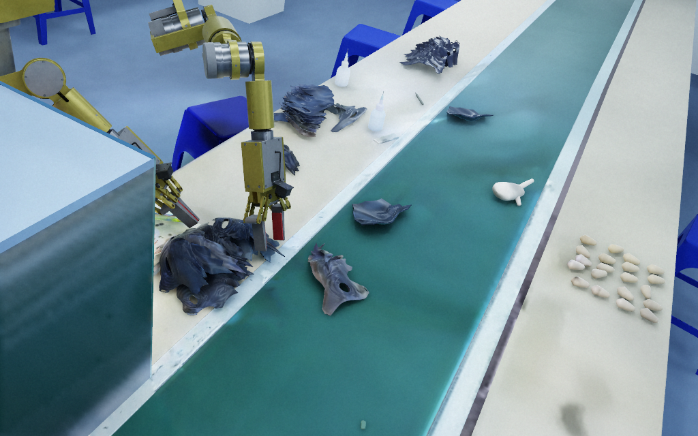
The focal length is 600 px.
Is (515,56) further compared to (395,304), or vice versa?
(515,56)

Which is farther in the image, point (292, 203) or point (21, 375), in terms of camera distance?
point (292, 203)

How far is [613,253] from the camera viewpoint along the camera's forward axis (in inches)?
56.07

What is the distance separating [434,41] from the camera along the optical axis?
7.154 ft

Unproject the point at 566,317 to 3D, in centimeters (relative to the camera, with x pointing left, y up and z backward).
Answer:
(-44.4, -20.2, -121.6)

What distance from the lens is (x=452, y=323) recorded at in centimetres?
114.6

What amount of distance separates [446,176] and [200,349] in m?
0.84

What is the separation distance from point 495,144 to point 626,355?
799mm

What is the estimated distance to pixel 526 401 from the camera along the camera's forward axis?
40.25 inches

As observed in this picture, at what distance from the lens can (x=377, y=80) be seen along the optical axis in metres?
1.99

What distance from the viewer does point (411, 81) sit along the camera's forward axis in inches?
80.03

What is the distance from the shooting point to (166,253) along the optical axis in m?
1.09

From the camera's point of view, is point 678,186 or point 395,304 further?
point 678,186

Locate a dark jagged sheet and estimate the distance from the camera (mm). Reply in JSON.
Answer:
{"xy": [388, 212], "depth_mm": 1391}

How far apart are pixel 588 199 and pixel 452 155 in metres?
0.39

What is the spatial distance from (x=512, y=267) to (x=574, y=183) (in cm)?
49.5

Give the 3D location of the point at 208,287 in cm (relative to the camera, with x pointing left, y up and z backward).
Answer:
(25.1, -12.5, -106.9)

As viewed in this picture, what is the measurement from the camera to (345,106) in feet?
5.77

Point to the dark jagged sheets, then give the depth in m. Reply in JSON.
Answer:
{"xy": [188, 268], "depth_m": 1.061}
